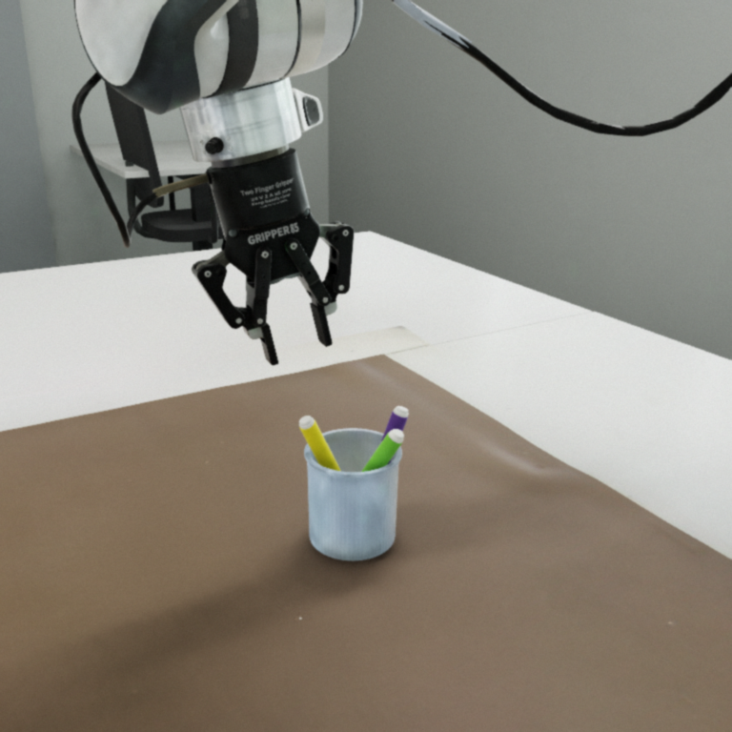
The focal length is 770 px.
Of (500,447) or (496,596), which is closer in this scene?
(496,596)

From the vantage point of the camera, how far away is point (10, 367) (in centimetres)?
114.4

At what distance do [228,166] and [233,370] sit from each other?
0.59m

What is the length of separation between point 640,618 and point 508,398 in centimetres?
45.0

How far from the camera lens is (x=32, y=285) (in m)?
1.54

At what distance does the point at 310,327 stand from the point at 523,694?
0.85 meters

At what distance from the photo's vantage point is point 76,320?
4.419 feet

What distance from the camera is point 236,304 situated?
1.45 meters

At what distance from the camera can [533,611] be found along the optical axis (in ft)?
2.15

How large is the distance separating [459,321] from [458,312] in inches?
2.19

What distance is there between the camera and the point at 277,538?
2.450 ft

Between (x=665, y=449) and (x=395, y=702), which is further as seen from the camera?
(x=665, y=449)

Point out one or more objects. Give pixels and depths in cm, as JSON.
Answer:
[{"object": "yellow pen", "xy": [307, 426], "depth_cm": 69.1}, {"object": "green pen", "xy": [391, 442], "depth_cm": 68.0}]

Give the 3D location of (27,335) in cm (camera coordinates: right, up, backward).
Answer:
(-56.1, 5.0, -127.1)

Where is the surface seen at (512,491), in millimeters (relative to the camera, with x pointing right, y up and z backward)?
(159, -136, -836)

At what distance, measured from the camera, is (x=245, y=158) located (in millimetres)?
584

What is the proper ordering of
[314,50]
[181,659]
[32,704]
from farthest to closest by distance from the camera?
[181,659] > [32,704] > [314,50]

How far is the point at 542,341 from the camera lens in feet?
4.21
